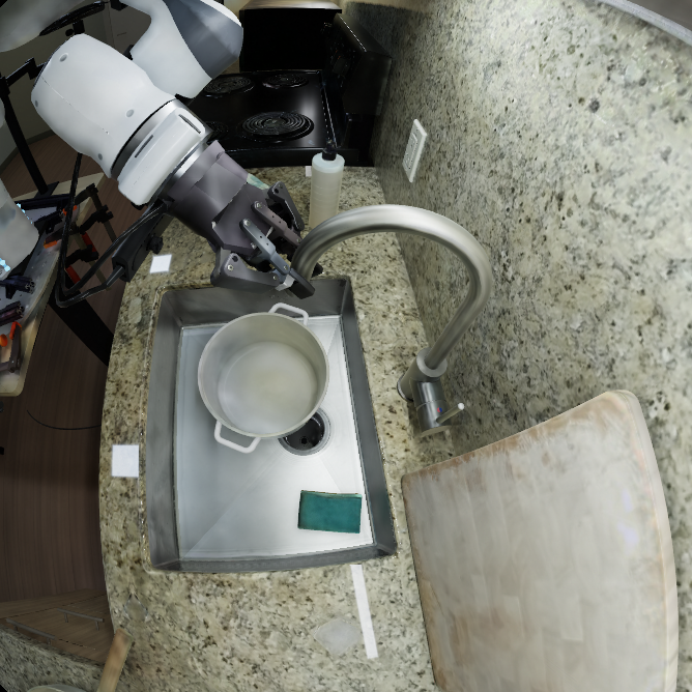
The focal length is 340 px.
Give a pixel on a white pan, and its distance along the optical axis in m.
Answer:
(122, 649), 0.279 m

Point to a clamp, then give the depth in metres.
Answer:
[15,361], 0.446 metres

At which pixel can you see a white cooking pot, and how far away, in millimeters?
[243,381], 712 millimeters

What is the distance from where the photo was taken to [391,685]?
1.103ft

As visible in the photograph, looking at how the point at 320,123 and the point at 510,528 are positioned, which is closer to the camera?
the point at 510,528

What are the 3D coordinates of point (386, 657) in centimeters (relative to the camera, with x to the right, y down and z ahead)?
(5.3, 46.6, 36.2)

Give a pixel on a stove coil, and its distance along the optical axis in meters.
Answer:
(277, 125), 0.844 meters

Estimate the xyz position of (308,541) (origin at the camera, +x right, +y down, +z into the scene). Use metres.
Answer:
(-0.076, 0.369, 0.577)

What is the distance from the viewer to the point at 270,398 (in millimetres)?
703

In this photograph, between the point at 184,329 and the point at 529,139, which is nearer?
the point at 529,139

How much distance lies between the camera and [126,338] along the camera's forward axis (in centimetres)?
56.3

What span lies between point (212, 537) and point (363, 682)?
1.244 feet

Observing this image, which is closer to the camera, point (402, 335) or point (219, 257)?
point (219, 257)

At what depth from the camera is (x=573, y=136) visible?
21.8 cm

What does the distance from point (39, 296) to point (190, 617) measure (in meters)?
0.685

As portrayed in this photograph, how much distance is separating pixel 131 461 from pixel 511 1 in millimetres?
836

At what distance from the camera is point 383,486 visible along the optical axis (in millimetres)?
519

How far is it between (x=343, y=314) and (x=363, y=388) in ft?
0.741

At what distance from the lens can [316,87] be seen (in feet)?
3.466

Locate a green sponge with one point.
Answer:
(337, 505)

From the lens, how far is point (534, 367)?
32.5 cm

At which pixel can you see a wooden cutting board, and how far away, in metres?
(578, 506), 0.208 metres

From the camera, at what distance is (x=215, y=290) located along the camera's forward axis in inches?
26.16
